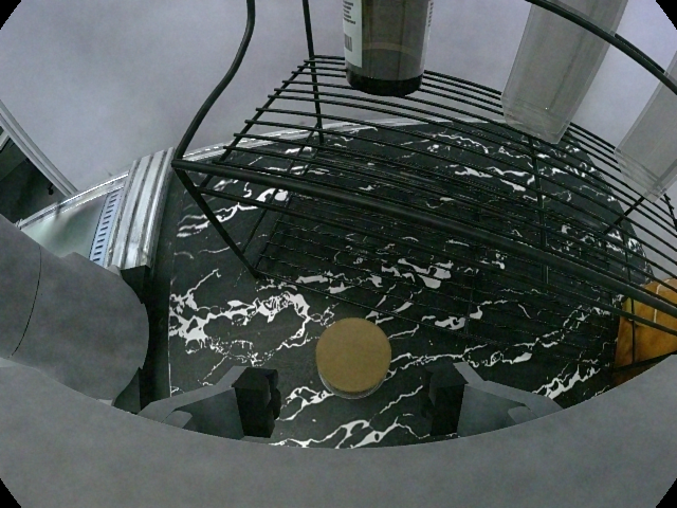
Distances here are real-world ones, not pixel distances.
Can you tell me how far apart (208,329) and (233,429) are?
0.718ft

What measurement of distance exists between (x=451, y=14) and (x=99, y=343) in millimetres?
564

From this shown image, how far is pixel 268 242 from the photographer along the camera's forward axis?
28.1 centimetres

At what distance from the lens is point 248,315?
0.263m

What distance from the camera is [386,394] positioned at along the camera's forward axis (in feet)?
0.737

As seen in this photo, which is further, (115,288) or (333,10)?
(333,10)

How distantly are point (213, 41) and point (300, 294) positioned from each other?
337 millimetres

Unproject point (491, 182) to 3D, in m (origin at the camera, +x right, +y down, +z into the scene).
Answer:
(0.204, -0.095, 0.326)

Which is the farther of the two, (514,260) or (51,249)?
(51,249)

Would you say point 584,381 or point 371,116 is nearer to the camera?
point 584,381

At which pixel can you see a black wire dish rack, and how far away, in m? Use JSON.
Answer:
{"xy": [651, 302], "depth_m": 0.079}

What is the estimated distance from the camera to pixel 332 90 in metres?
0.371

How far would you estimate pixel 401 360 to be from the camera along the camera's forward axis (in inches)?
9.36

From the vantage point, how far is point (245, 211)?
32.1 cm

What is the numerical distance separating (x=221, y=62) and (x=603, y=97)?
63.3 cm

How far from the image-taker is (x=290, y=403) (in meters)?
0.224

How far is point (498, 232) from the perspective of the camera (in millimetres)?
131

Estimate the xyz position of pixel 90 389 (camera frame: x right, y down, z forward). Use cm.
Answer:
(-24.4, 13.4, 17.4)
